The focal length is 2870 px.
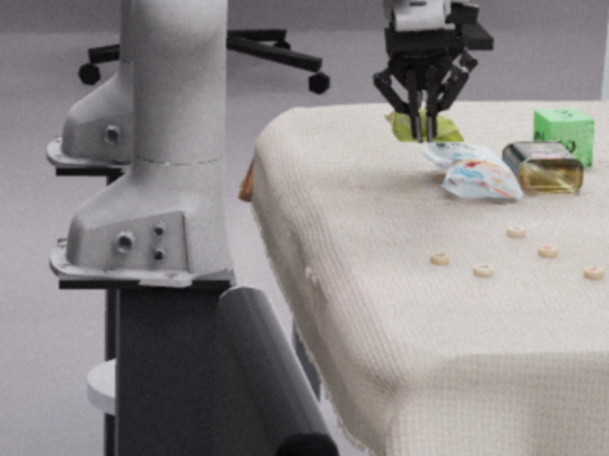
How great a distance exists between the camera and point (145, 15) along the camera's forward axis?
129.80 inches

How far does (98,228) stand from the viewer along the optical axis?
3.427 metres

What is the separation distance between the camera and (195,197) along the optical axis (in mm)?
3426

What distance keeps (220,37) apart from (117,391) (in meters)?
0.474

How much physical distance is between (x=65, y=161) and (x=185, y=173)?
1.718 feet

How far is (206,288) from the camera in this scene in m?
3.427

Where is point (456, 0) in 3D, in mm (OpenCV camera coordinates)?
(200, -301, 3800)

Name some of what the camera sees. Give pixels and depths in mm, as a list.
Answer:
- black luncheon meat tin (540, 166): 3858 mm
- white snack bag (464, 177): 3808 mm

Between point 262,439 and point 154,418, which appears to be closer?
point 262,439

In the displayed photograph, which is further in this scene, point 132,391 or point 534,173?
point 534,173

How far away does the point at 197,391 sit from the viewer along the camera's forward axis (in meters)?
3.479

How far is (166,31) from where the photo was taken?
10.803 ft

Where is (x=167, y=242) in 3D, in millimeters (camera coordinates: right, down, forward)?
(-163, 18, 3427)

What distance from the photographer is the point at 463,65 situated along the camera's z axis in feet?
12.802

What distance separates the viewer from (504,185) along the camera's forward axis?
382.4 centimetres

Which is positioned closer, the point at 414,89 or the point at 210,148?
the point at 210,148

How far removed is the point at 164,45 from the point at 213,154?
18.1 cm

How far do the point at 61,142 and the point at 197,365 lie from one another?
2.110 feet
